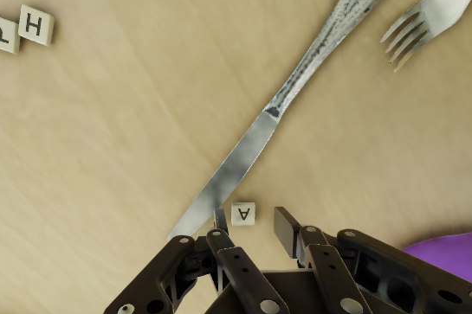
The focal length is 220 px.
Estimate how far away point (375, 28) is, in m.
0.148
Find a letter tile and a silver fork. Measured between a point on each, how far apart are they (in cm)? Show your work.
Letter tile: at (246, 218), depth: about 17.6 cm
Silver fork: at (433, 10), depth: about 14.4 cm
Gap across the image: about 18.7 cm
Depth gap = 17.6 - 14.4 = 3.2 cm
Total distance = sqrt(gap across the image^2 + depth gap^2) = sqrt(18.7^2 + 3.2^2) = 19.0 cm
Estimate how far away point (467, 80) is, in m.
0.157
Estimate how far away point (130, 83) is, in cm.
15.5
